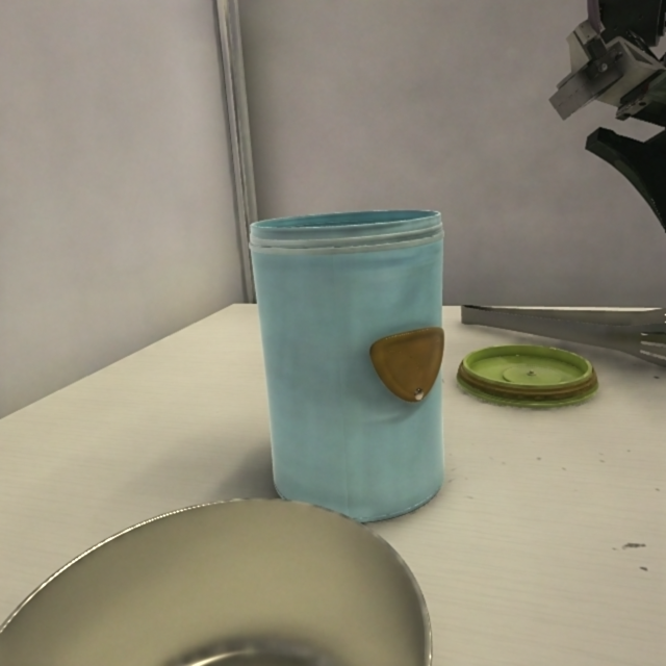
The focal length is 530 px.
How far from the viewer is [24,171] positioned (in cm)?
49.2

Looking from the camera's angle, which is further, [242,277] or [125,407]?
[242,277]

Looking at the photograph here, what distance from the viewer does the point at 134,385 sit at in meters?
0.510

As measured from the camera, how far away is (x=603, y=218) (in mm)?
729

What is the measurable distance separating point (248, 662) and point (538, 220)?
70.3cm

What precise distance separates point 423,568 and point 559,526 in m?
0.078

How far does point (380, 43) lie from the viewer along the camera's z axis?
0.750 m

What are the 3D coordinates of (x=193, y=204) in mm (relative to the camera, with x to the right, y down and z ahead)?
(-200, -183, 759)

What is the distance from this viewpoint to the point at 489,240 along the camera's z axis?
0.781m

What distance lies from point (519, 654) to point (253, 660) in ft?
0.331

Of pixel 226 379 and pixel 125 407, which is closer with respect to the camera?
pixel 125 407

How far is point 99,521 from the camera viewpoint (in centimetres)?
30.1

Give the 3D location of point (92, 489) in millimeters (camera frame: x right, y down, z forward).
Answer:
(-151, 98, 334)

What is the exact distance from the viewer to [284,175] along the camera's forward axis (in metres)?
0.846

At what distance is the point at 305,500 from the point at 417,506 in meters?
0.062

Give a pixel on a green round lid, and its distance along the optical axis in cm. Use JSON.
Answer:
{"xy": [551, 370], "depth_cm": 45.1}

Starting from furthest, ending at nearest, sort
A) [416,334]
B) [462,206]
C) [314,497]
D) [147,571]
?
1. [462,206]
2. [314,497]
3. [416,334]
4. [147,571]

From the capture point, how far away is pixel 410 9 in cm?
72.7
